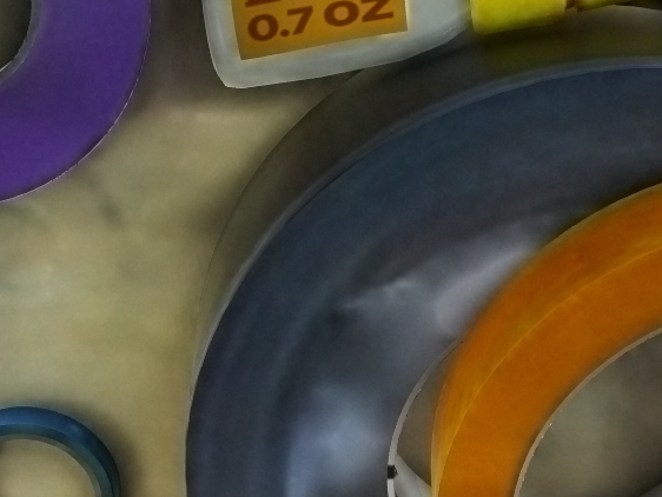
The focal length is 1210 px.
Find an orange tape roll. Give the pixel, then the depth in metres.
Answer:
(522, 345), 0.185 metres

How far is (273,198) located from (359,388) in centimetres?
3.7

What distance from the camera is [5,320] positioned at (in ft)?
0.837

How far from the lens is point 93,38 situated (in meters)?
0.212

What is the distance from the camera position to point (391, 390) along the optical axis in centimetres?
21.0

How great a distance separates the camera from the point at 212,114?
0.792ft

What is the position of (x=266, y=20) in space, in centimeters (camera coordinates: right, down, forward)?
(-1.1, -4.0, 21.7)

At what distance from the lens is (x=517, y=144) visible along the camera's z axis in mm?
193

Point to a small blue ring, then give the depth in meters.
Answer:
[42,419], 0.258 meters

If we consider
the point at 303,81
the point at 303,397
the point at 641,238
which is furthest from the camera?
the point at 303,81

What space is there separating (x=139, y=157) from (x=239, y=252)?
43mm

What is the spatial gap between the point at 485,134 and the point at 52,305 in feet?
0.355

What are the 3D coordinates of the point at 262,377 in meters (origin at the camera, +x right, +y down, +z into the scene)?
(-0.012, 0.022, 0.206)

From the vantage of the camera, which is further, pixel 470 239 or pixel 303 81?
pixel 303 81

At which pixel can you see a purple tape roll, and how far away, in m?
(67, 54), 0.211 m

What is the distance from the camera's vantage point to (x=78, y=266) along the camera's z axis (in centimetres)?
25.1

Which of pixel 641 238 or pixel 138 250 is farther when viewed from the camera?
pixel 138 250

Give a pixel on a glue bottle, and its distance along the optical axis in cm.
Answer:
(346, 12), 21.5 cm

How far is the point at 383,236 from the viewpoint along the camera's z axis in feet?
0.649

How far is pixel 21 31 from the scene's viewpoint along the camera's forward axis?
0.769 ft

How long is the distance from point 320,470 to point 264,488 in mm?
11
